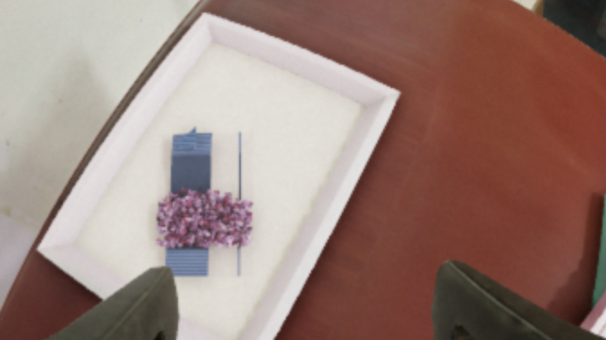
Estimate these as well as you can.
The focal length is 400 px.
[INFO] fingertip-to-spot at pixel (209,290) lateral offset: Left by 0.040 metres
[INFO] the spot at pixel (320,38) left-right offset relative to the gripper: Right by 0.024 metres
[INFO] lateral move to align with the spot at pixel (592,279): Right by 0.198 metres
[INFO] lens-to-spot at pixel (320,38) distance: 0.249 metres
